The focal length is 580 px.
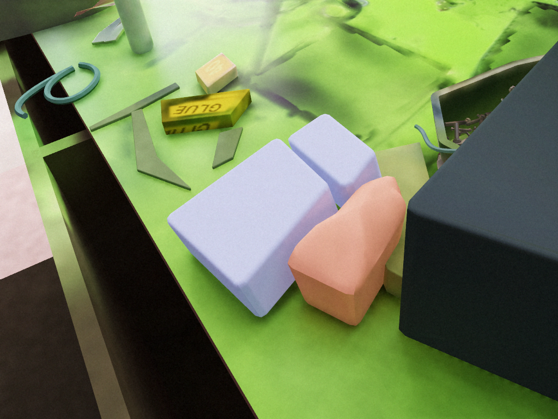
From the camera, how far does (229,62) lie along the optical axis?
2.227ft

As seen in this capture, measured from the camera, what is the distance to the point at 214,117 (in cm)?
61.1

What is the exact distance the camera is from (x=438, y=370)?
41.5 cm

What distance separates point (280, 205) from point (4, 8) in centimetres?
55.0

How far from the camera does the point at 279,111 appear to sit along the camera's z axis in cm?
63.3

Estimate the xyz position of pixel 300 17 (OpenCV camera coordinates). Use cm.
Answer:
(2.8, -24.9, 75.6)

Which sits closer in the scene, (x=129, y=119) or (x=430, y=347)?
(x=430, y=347)

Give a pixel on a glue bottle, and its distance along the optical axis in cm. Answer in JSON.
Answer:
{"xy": [137, 30], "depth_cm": 71.6}

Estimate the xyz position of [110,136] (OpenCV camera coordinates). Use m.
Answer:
(-0.185, -0.080, 0.637)

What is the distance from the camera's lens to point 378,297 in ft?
1.514

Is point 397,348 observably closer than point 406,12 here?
Yes

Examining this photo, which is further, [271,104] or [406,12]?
[406,12]

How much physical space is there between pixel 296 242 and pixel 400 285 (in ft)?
0.282

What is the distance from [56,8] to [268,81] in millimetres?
341

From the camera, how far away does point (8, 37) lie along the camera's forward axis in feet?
2.644

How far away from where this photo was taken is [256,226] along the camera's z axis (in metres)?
0.442

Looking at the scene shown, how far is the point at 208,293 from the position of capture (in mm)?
483

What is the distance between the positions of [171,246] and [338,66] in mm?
301
